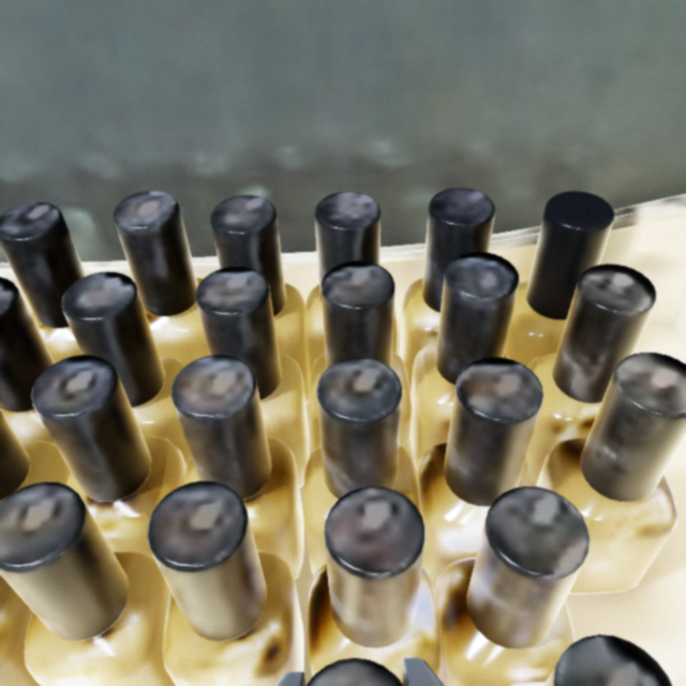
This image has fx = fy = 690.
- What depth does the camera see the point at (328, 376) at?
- about 127 mm
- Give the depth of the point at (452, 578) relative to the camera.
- about 132 mm
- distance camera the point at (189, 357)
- about 186 mm
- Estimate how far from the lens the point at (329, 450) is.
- about 131 mm
